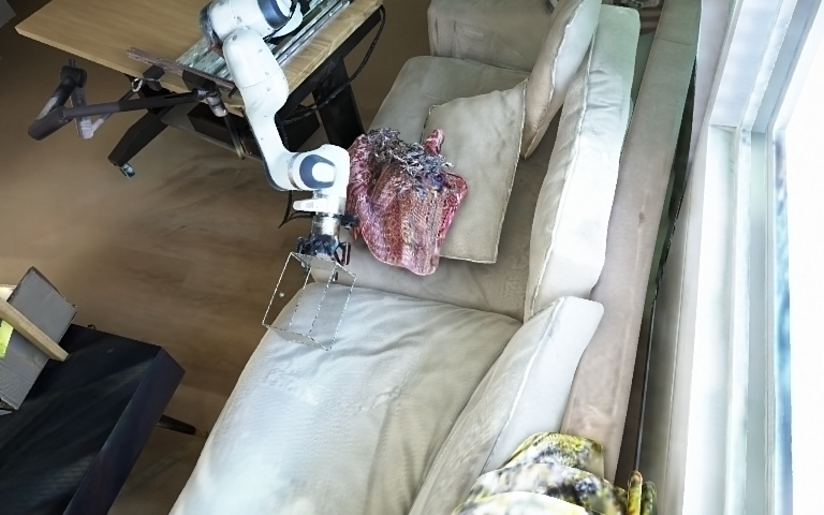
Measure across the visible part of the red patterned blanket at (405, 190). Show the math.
Physical size: about 33.0 cm
Edge pixels: (403, 266), (407, 143)
Size in the image = sqrt((407 - 403)^2 + (266 - 143)^2) = 123 px
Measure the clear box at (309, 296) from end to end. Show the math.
Physical size: about 23.0 cm
Edge pixels: (294, 342), (323, 258)
Size in the image = sqrt((323 - 294)^2 + (342 - 258)^2) = 89 px
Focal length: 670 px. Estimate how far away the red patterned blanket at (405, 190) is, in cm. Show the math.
Distance = focal length * physical size / size in the image = 670 * 33.0 / 123 = 179.8 cm
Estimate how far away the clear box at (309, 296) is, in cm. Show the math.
Distance = focal length * physical size / size in the image = 670 * 23.0 / 89 = 173.1 cm
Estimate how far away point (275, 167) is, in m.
1.704
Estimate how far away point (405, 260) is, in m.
1.722
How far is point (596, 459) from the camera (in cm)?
113.3
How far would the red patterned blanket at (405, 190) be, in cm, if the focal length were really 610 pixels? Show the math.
Distance = focal length * physical size / size in the image = 610 * 33.0 / 123 = 163.7 cm
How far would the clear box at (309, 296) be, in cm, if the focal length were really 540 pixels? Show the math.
Distance = focal length * physical size / size in the image = 540 * 23.0 / 89 = 139.6 cm
